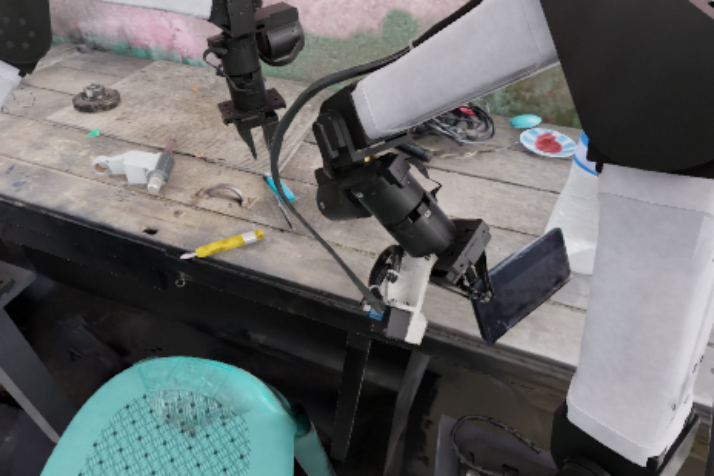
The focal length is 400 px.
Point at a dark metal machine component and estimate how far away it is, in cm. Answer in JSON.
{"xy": [91, 97], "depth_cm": 95.1}
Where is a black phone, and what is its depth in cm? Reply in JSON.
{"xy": [536, 271], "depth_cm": 48.9}
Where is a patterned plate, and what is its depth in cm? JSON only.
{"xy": [539, 139], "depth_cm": 88.4}
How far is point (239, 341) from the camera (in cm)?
113.8
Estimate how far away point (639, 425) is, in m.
0.25
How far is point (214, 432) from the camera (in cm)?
55.0
